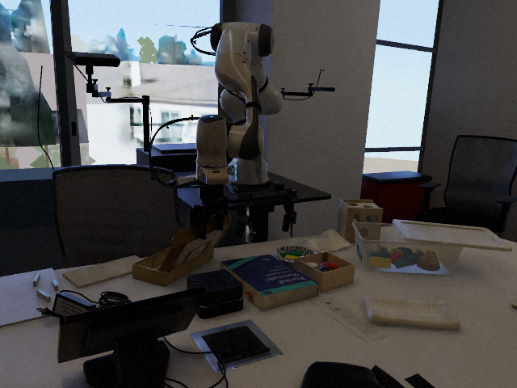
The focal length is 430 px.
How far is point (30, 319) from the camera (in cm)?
103.1
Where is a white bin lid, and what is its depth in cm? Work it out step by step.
Pixel: (464, 232)
Edges: (396, 229), (503, 240)
Apparent span = √((503 - 396)² + (240 - 229)²) = 108 px
True span ≈ 34.3 cm
Distance from the camera = focal length × true span / apparent span = 430 × 34.3 / 108 = 136.6 cm
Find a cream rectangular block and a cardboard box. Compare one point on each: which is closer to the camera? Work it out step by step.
Cream rectangular block: at (404, 315), depth ≈ 108.1 cm
Cardboard box: at (179, 255), depth ≈ 120.5 cm
Depths: 108.1 < 120.5
Answer: cream rectangular block
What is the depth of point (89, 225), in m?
1.568
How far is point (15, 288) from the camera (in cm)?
117.6
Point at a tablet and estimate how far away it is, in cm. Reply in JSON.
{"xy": [117, 368], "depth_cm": 80.0}
